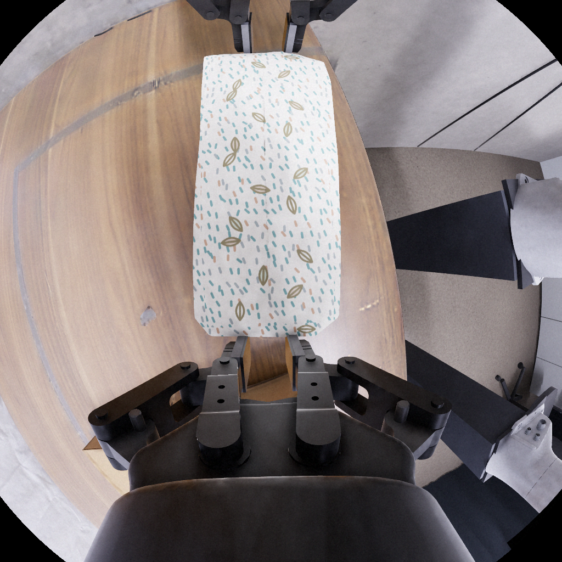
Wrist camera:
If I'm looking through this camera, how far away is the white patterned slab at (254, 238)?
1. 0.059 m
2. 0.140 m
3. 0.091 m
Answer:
2
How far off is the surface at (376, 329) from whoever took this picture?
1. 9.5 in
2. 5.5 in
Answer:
1
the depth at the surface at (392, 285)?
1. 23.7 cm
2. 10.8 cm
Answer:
1
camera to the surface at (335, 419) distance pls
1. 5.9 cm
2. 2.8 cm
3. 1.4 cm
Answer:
1
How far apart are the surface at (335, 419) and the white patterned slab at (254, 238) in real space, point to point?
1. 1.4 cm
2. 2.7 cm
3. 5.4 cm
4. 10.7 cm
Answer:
4
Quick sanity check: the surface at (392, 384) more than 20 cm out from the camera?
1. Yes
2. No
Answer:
2
